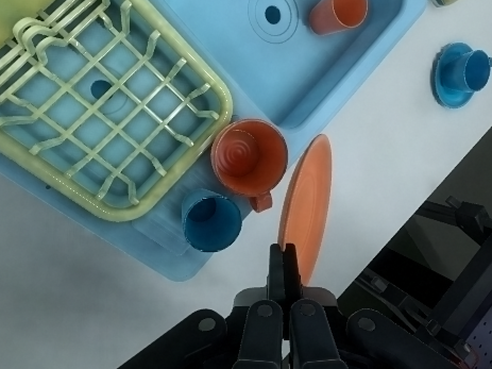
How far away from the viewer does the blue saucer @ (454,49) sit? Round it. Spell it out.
Forty-seven centimetres.
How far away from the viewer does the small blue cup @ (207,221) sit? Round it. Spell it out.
Twenty-six centimetres.
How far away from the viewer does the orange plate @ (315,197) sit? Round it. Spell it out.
Twenty-one centimetres.
